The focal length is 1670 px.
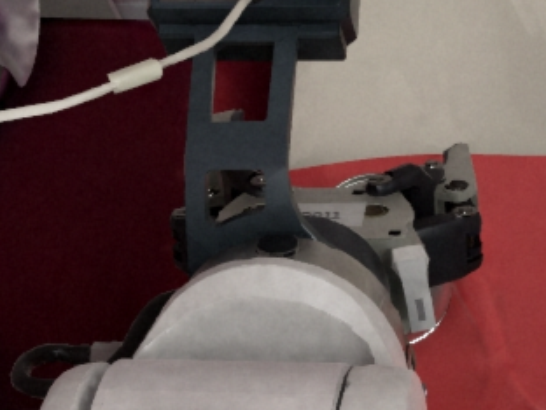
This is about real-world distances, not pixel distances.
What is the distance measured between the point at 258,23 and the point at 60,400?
0.157 m

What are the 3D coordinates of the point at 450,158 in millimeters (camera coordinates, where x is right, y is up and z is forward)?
(68, 18, 637)

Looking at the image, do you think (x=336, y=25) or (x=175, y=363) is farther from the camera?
(x=336, y=25)

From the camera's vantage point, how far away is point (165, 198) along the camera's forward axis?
120.7 cm

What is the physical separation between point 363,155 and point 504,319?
0.127 metres

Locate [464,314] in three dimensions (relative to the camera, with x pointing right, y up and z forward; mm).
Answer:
(102, -58, 886)

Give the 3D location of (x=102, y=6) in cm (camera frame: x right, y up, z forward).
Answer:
(-13.7, 15.9, 135.0)

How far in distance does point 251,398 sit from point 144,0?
94.7cm

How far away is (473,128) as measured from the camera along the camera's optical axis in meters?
0.929

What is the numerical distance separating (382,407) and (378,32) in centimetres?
56.9

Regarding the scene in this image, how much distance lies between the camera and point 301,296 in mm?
486

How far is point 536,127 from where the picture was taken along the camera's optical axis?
3.027 ft

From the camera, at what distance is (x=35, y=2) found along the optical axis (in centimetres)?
114.8

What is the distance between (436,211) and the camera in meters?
0.615

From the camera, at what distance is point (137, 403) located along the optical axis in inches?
16.80

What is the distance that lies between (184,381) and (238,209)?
162mm

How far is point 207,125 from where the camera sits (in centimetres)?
52.3

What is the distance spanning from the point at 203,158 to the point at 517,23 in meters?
0.467

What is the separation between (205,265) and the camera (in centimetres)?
52.0
